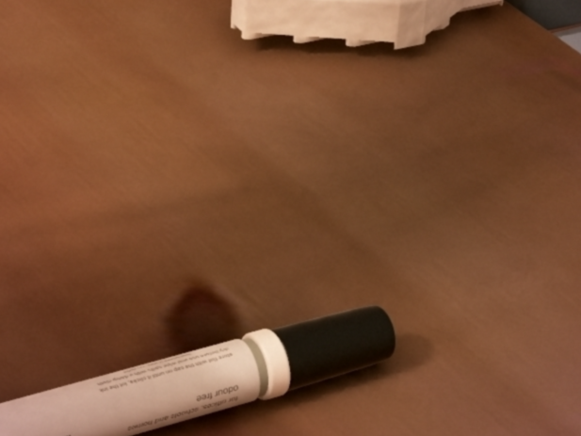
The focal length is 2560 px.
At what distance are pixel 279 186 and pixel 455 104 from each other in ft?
0.236

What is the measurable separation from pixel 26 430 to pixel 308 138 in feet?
0.576

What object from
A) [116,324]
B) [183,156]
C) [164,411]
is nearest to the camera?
[164,411]

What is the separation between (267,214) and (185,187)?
2.6 centimetres

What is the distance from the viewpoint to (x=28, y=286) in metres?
0.666

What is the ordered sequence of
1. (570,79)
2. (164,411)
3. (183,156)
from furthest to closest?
1. (570,79)
2. (183,156)
3. (164,411)

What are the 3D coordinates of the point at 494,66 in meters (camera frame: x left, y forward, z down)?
(-0.062, 0.778, -0.046)

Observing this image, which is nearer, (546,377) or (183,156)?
(546,377)

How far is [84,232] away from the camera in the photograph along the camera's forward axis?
27.15 inches

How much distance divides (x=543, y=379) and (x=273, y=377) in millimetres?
71

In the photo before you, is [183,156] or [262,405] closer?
[262,405]

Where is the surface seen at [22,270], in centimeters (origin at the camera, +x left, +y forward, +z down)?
(7.0, 67.2, 1.4)

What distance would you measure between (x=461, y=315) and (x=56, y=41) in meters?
0.183

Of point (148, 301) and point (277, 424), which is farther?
point (148, 301)

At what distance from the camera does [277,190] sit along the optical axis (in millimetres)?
712

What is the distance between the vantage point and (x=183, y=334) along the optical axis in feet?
2.134

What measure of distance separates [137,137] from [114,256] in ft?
0.208

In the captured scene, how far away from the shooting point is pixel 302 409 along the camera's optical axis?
2.053 feet

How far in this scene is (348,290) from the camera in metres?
0.671

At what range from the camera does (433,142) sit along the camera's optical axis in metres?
0.738

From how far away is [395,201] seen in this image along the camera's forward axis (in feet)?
2.327

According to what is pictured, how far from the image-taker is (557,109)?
0.757m

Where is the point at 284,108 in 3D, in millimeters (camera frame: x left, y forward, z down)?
(2, 751, -32)
